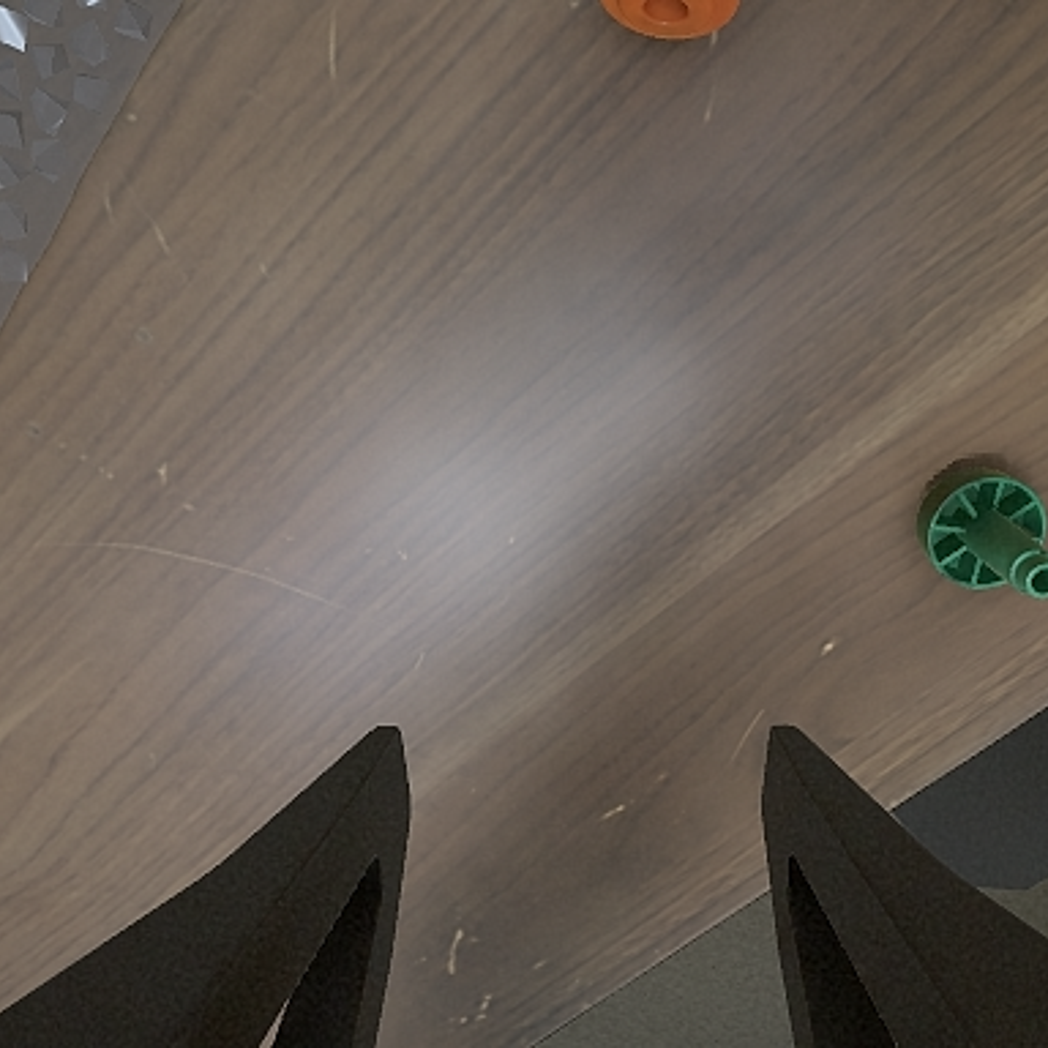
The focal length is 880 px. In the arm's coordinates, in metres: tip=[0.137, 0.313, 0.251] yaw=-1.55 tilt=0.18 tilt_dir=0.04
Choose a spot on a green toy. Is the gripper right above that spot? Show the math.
Green toy: at (962, 528)
Spot straight below the gripper: (594, 446)
Offset right in the picture: about 0.105 m
Offset up in the picture: about -0.021 m
Picture right, in the arm's axes = (cos(yaw), sin(yaw)) = (cos(-1.55), sin(-1.55)) = (0.021, -1.000)
Picture up, in the arm's axes = (-sin(yaw), cos(yaw)) = (1.000, 0.021)
Move = offset right * picture right + offset up * picture up = 0.105 * (0.021, -1.000) + (-0.021) * (1.000, 0.021) = (-0.019, -0.105) m
Goal = tip + move = (0.137, 0.313) + (-0.019, -0.105) = (0.118, 0.208) m
Distance to move = sqrt((-0.019)^2 + (-0.105)^2) = 0.107 m
Lined up (within 0.02 m)? 0.107 >= 0.02, so no
